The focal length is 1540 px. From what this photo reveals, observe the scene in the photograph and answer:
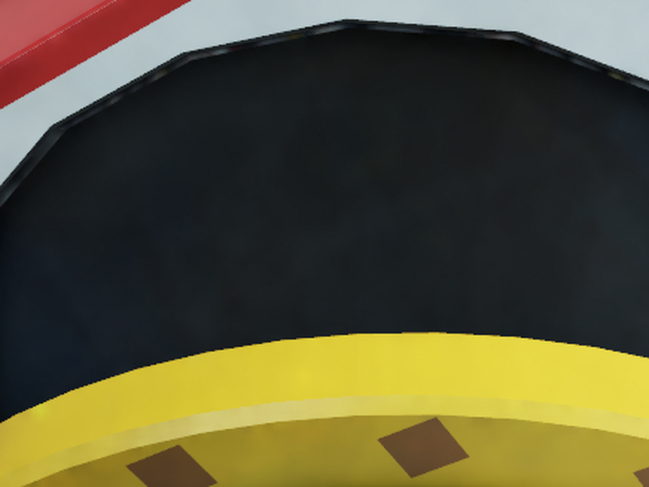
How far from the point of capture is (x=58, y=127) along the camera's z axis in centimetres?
11.5

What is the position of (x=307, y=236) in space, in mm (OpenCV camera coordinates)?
(-1, -1, 125)

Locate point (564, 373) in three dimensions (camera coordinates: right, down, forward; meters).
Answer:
(0.011, 0.006, 0.067)

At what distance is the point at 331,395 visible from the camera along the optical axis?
0.218 ft

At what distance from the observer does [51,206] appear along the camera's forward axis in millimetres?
125

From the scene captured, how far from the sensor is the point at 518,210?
0.12 metres

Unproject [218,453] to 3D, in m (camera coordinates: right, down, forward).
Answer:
(-0.005, 0.009, 0.068)

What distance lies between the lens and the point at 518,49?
11.3cm

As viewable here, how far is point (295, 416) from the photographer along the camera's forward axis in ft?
0.22

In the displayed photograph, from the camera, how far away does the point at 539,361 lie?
6.8cm

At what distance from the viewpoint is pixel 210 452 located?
0.224ft

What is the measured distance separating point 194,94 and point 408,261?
0.02 m

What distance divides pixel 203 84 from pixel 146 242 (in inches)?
0.64

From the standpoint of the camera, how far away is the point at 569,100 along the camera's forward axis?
116 millimetres
